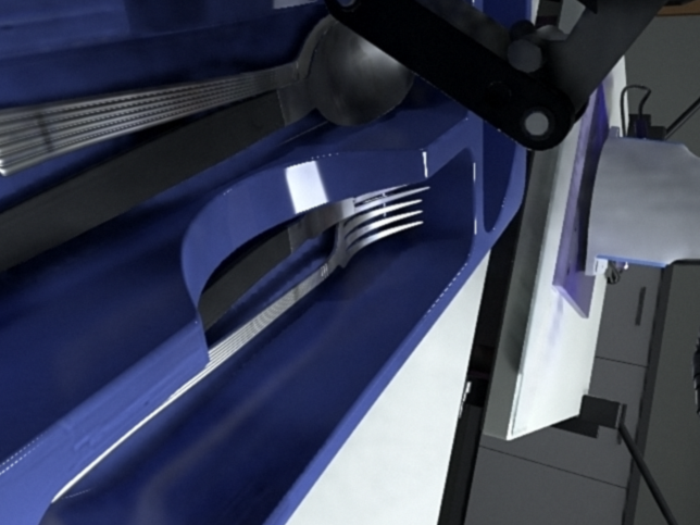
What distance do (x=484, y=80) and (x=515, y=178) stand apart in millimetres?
232

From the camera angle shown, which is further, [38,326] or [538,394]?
[538,394]

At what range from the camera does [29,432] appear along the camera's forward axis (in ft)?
0.315

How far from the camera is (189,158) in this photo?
0.549 ft

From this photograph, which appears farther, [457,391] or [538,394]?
[538,394]

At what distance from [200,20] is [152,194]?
0.049 metres

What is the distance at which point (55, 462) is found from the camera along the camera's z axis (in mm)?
98

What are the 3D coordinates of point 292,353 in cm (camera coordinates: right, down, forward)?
(-2.1, 3.3, 21.8)

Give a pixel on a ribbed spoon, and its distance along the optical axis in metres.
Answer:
(53, 127), 0.135 metres

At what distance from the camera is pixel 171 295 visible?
0.430ft

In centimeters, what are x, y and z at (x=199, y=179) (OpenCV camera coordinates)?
(-4.5, -2.5, 18.1)

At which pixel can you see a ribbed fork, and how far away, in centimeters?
[252,326], 20.2 centimeters

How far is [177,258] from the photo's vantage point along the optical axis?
145 millimetres

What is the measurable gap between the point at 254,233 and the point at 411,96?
112 millimetres

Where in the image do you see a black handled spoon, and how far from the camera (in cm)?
(83, 197), 14.1 cm

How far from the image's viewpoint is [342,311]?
0.796 ft

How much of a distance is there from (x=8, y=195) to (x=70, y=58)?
3.5cm

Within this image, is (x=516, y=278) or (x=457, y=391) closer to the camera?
(x=457, y=391)

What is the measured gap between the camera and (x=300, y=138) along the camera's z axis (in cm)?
22.3

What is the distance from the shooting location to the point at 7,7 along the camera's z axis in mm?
81
